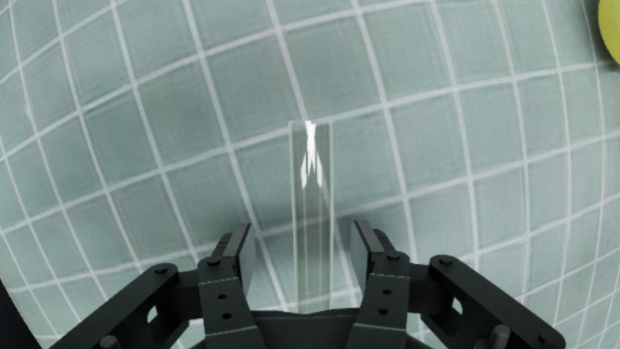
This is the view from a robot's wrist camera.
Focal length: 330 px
Q: By how much, and which way, is the spot at x=23, y=149 off to the side of the gripper, in m? Just the number. Use signs: + is left.
A: 0.175
Q: By how much, and which way, is the spot at x=8, y=159 off to the side of the gripper, in m? Just the number. Use signs: + is left.
A: 0.192
Q: How much more must the gripper move forward for its fingers to be level with the spot at x=23, y=149, in m? Just the number.
A: 0.016
Q: Distance from the jaw tips to the spot at x=8, y=159 along the approach axis, in m? Just the number.
A: 0.017
Q: Looking through the gripper camera, what's the vertical distance between the gripper's aim line and the spot at x=23, y=149, in m? Just the number. Use signs: + is up.
A: 0.048
Q: in the cam frame, jaws up or down toward the spot at x=8, y=159
A: up
